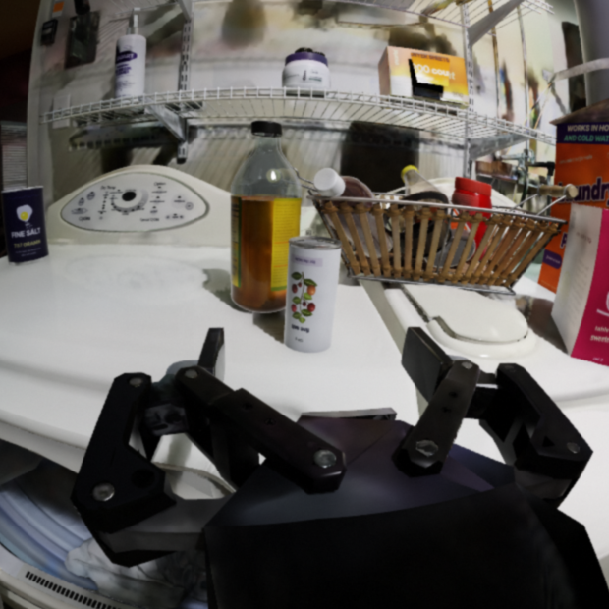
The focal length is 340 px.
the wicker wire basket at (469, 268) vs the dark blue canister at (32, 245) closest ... wicker wire basket
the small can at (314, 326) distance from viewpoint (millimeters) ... 258
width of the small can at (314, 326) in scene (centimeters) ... 3.9
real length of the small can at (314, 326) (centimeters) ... 9.5
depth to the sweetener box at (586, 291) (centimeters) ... 21.9
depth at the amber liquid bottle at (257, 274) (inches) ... 12.7
